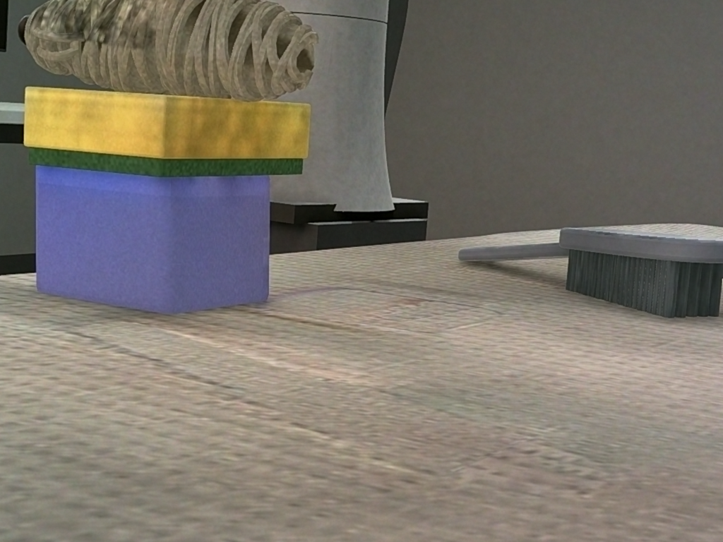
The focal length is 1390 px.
Input: i need the depth for the gray cleaning brush at (x=658, y=262)
(in m) Format: JSON
Output: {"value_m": 0.617}
Input: From the camera, how far is the yellow sponge block at (x=128, y=134), in m? Format: JSON
Output: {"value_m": 0.511}
Input: distance from camera to the spot at pixel (x=398, y=232), in m? Format: JSON
Output: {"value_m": 1.056}
Input: How much farther away does the spot at pixel (x=636, y=247) sit than the spot at pixel (x=171, y=20), in m? Format: JSON
Output: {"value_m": 0.085}
Input: What distance separates the spot at pixel (x=642, y=260) from the camera, in m? Format: JSON
Output: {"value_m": 0.628}
